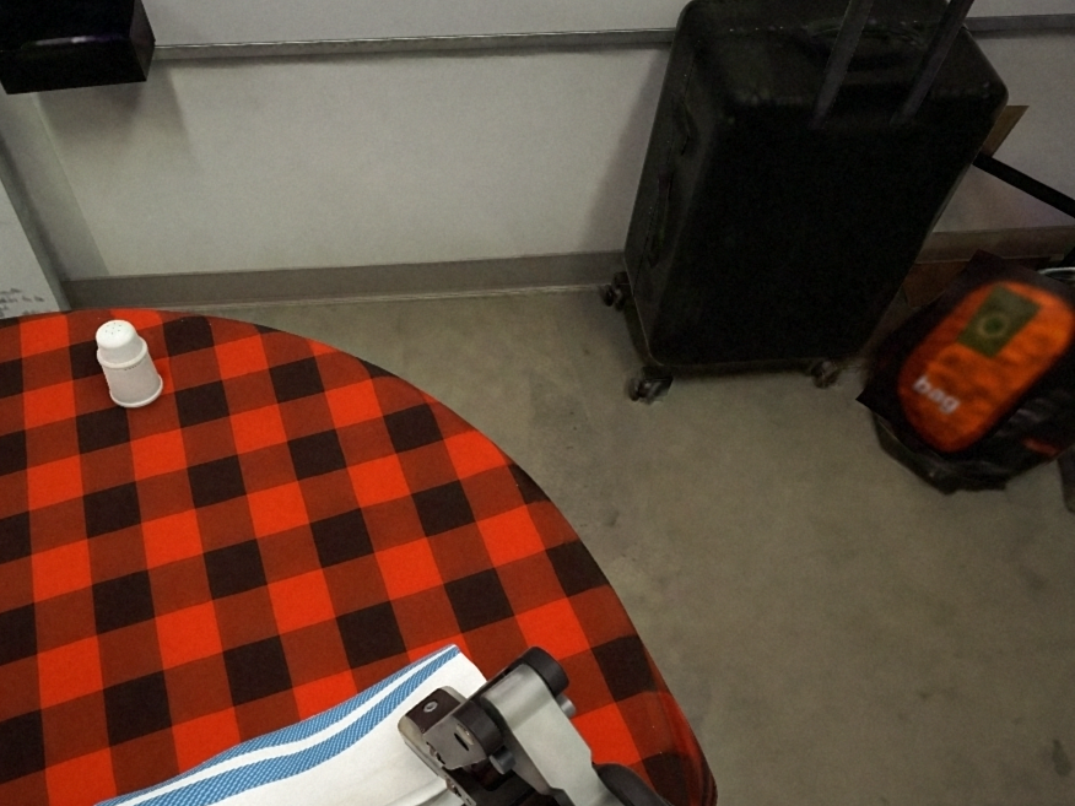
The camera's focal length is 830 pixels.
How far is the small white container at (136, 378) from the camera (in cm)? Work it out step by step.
Actual span ≈ 7.7 cm
Edges: (107, 322), (144, 406)
Span in the image = √((144 - 107)² + (406 - 322)²) = 92 px
Depth = focal length × actual span / span in the image = 830 × 7.7 / 92 = 69.5 cm
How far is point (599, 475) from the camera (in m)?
1.544
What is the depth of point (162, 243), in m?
1.624
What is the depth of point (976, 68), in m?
1.206
